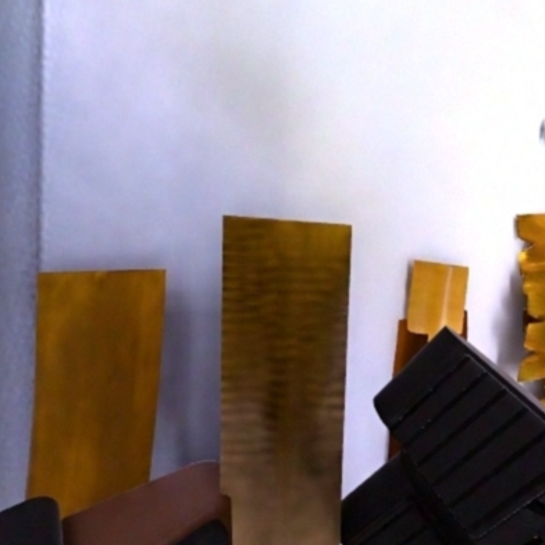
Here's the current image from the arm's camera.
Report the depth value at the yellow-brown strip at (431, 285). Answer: 9.9 cm
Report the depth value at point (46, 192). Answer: 8.7 cm
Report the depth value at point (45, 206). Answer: 8.7 cm
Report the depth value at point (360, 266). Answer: 9.9 cm
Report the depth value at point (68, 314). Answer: 8.3 cm
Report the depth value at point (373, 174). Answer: 10.0 cm
